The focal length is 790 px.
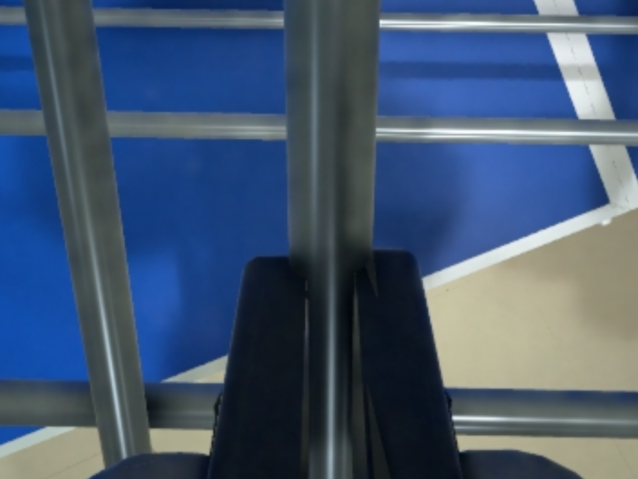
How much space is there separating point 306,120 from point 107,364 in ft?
0.233

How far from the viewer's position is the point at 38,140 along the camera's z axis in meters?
0.427

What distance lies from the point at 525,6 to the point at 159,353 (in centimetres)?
29.9

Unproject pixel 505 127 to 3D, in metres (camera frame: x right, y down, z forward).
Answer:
(0.060, -0.036, 0.253)

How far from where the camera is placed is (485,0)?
382 millimetres

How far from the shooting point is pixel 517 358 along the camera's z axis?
1443mm

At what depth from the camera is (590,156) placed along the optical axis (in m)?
0.424

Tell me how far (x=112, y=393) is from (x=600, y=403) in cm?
8.4

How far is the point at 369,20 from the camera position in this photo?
0.065 meters

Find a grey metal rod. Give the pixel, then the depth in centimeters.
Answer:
[114, 366], 12.5 centimeters

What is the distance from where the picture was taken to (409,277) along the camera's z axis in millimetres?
76

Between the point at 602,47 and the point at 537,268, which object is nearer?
the point at 602,47

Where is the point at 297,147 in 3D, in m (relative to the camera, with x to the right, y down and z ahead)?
(-0.002, -0.008, 0.071)

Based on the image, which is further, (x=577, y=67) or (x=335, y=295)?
(x=577, y=67)

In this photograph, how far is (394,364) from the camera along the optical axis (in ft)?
0.211

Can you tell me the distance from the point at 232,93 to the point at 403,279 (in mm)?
349

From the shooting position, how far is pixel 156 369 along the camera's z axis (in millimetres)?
509

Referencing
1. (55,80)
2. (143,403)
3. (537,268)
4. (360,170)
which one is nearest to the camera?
(360,170)
